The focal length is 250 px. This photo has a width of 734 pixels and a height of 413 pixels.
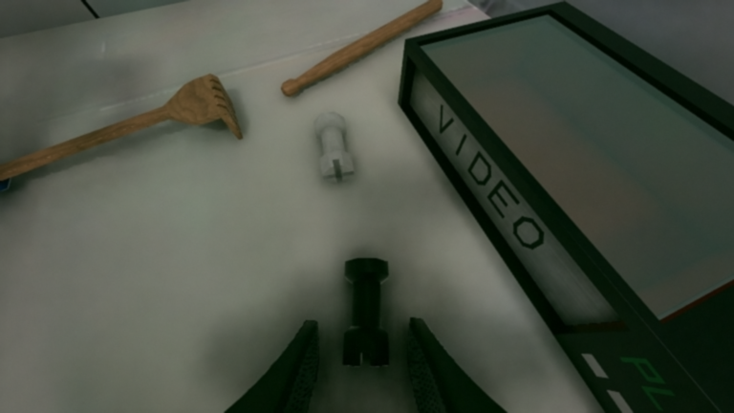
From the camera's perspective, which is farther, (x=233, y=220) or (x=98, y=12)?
(x=98, y=12)

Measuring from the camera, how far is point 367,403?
0.112 meters

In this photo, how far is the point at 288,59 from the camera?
0.237 metres

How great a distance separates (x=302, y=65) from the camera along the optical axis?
0.763 feet

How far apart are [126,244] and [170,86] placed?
0.149 metres

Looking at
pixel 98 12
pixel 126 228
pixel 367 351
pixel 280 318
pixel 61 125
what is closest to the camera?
pixel 367 351

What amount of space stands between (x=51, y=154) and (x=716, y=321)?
335mm

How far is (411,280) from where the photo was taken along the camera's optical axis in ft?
0.453

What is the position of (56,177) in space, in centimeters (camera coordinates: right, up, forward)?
(-21.6, 2.0, 17.4)

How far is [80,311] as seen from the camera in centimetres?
13.2

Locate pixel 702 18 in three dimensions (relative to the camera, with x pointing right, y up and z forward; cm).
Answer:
(21.3, 11.9, 15.9)

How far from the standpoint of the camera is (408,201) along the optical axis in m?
0.162

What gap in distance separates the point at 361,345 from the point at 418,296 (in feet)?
0.140

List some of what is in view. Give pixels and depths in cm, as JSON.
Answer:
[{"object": "black rook", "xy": [364, 335], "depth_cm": 10.7}, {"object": "drumstick", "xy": [395, 26], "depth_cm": 24.1}]

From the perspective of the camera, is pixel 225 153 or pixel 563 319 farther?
pixel 225 153

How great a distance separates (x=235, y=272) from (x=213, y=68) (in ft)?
0.659

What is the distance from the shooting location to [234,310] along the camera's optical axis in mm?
132

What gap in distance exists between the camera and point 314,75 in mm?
211
